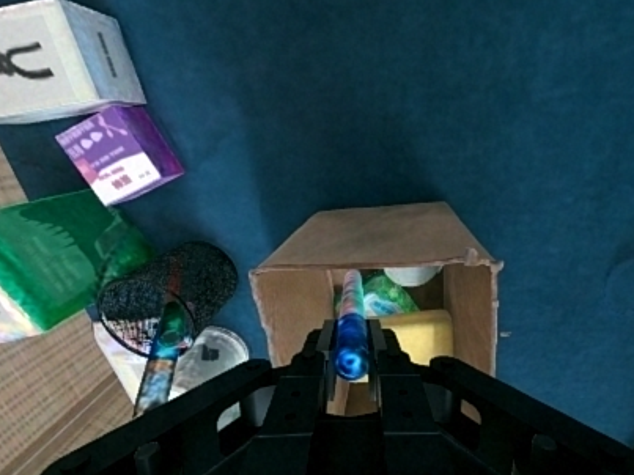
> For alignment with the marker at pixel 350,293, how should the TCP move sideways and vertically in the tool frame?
0.2 cm to the left, 0.9 cm up
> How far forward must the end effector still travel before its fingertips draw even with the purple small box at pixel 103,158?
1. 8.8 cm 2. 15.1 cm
2.
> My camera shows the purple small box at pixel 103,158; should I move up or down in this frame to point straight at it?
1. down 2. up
2.
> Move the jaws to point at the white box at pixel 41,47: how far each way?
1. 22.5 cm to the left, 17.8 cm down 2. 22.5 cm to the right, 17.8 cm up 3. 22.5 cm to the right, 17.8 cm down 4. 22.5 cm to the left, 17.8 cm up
4.
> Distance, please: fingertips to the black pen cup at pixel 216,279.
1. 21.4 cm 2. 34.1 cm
1.
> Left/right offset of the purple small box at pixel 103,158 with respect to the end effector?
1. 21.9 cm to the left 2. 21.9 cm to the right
1.
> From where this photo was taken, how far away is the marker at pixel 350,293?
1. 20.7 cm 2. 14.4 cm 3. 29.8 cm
1.
